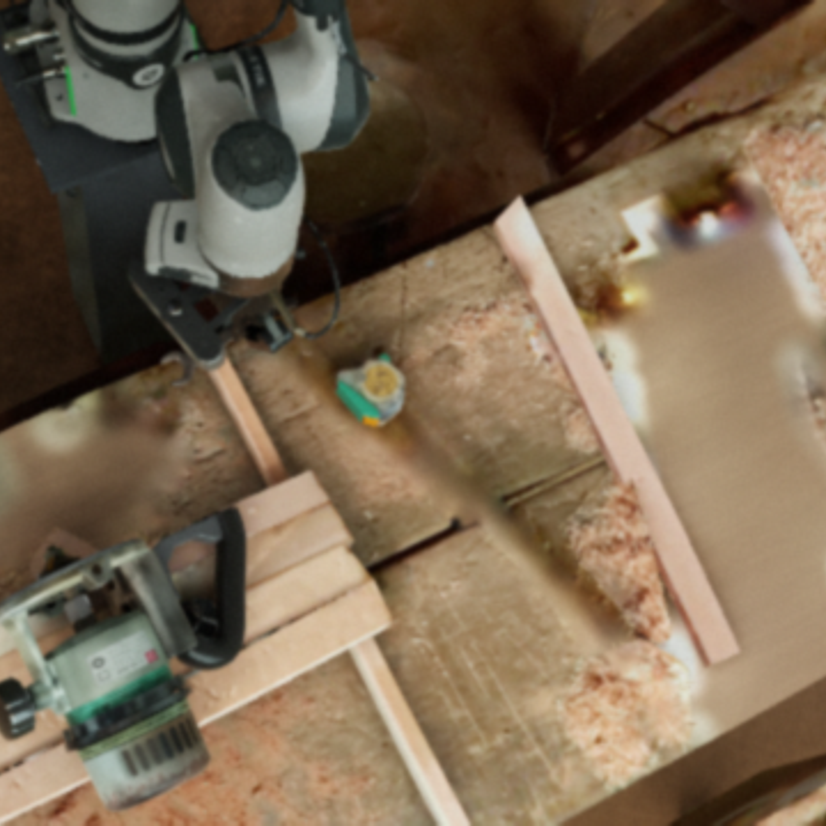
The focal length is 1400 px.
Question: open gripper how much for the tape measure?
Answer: About 0.07m.

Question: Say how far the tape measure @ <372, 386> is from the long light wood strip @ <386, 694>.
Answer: About 0.32m.

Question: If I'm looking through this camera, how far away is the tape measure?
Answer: About 1.47m.

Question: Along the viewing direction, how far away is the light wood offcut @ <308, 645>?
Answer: About 1.34m.

